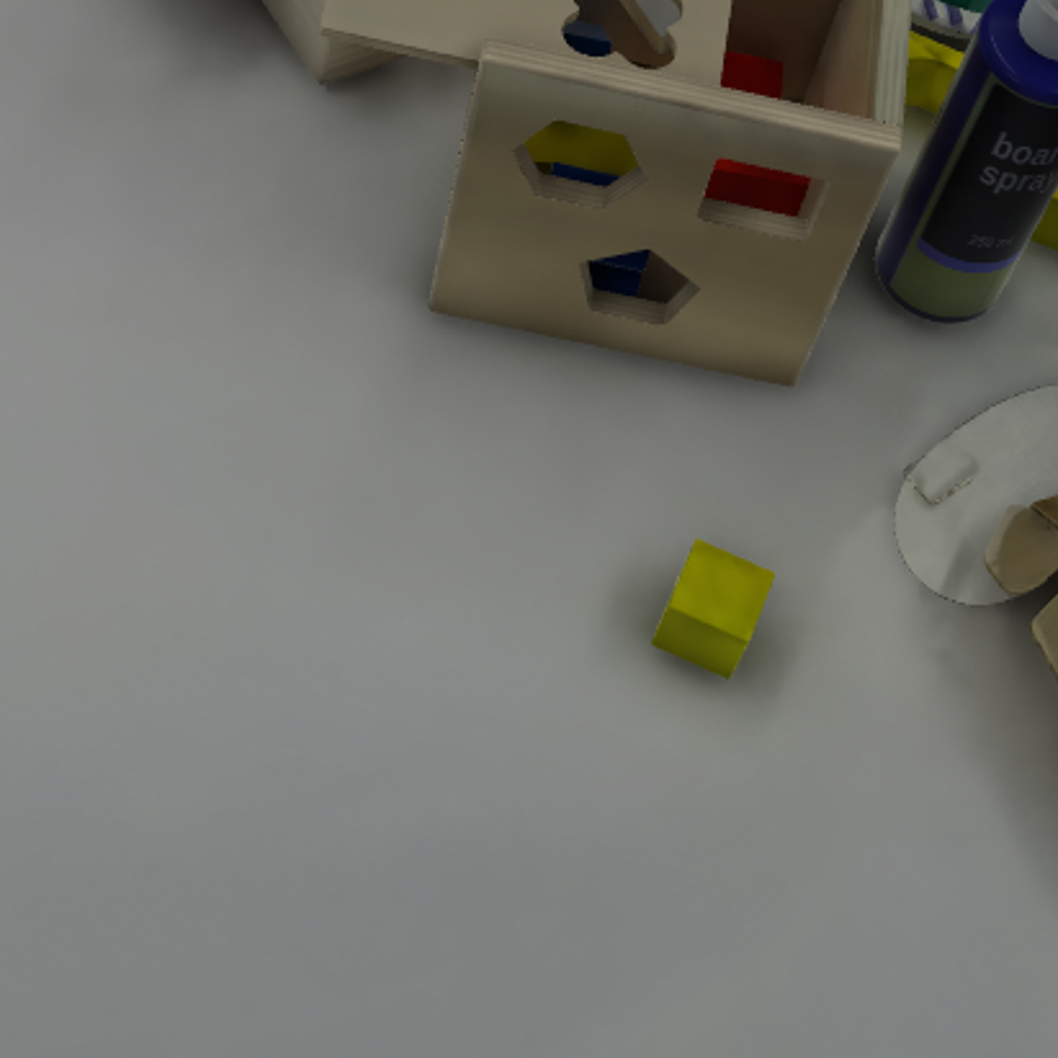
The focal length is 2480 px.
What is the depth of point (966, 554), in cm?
89.5
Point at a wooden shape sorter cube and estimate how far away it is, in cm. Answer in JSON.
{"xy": [729, 258], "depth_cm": 86.3}
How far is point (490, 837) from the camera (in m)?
0.806
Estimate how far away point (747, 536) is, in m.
0.885
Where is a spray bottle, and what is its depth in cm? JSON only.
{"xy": [989, 145], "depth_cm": 86.4}
